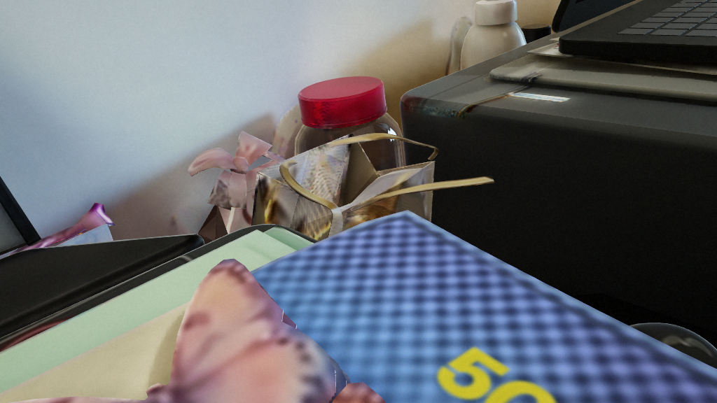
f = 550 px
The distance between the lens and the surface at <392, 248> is fourteen centimetres.
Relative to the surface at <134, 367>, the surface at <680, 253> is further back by fourteen centimetres.
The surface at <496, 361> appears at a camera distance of ten centimetres.
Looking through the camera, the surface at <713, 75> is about twenty-nine centimetres away.
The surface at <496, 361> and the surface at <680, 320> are twenty-one centimetres apart.
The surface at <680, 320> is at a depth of twenty-seven centimetres.
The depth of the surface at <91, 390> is eleven centimetres.
